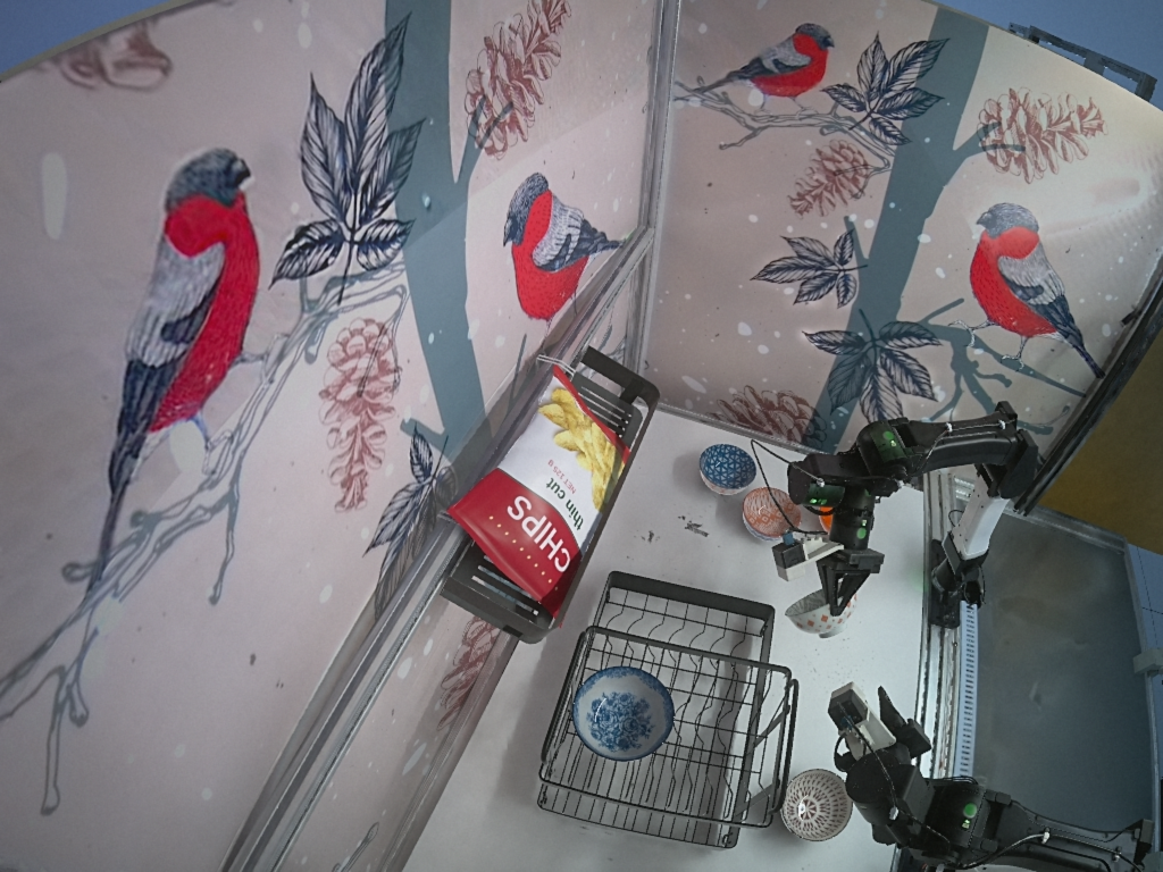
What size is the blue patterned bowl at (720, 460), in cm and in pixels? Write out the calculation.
True size ≈ 11.1 cm
Opposite edges: (701, 469), (756, 469)
Apparent size = 756 − 701 = 55 px
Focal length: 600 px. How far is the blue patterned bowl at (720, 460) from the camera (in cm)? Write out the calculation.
Distance from the camera = focal length × true size / apparent size = 600 × 11.1 / 55 = 121.1 cm
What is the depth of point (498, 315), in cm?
67.7
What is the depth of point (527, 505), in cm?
62.1
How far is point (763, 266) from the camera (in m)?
1.059
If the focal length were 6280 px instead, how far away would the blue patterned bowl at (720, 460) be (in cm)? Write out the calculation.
Distance from the camera = focal length × true size / apparent size = 6280 × 11.1 / 55 = 1267.4 cm
